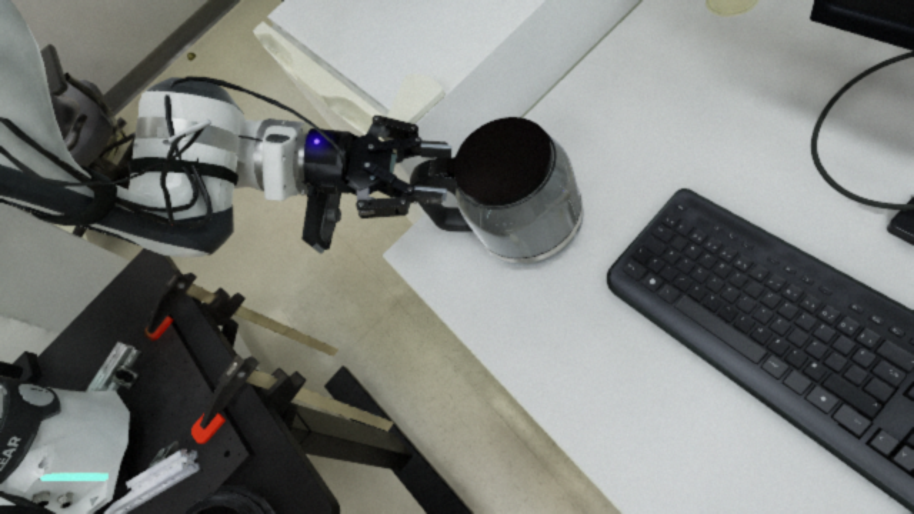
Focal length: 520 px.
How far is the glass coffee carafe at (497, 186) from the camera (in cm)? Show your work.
Actual size ≈ 18.7 cm
Endpoints: (467, 137), (544, 262)
Apparent size = √((544 − 467)² + (262 − 137)²) = 147 px
Distance from the camera = focal length × actual size / apparent size = 520 × 18.7 / 147 = 66.1 cm
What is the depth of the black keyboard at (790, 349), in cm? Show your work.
Actual size ≈ 16.1 cm
Endpoints: (756, 398), (846, 274)
Apparent size = √((846 − 756)² + (398 − 274)²) = 153 px
Distance from the camera = focal length × actual size / apparent size = 520 × 16.1 / 153 = 54.7 cm
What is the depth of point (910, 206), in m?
0.55
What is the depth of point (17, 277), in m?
1.06
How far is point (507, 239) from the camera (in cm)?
62.7
